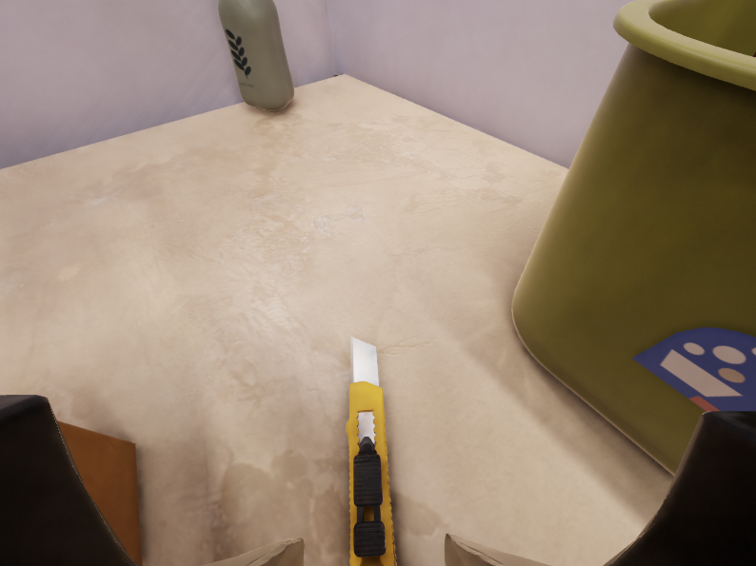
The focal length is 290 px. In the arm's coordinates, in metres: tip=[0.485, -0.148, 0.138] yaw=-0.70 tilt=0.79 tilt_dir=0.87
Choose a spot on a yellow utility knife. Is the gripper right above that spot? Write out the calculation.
Yellow utility knife: at (364, 428)
Going straight down, the gripper lands at: (374, 524)
Gap right in the image: about -0.006 m
Gap up in the image: about 0.043 m
Image right, in the arm's axes = (cos(yaw), sin(yaw)) = (cos(-0.70), sin(-0.70)) = (0.765, -0.644)
Image up, in the arm's axes = (-sin(yaw), cos(yaw)) = (0.644, 0.765)
Move = gap right * image right + gap up * image up = -0.006 * (0.765, -0.644) + 0.043 * (0.644, 0.765) = (0.023, 0.037) m
Goal = tip + move = (0.485, -0.148) + (0.023, 0.037) = (0.508, -0.111) m
Length of the move = sqrt(0.023^2 + 0.037^2) = 0.044 m
Lined up (within 0.02 m)? 0.044 >= 0.02, so no
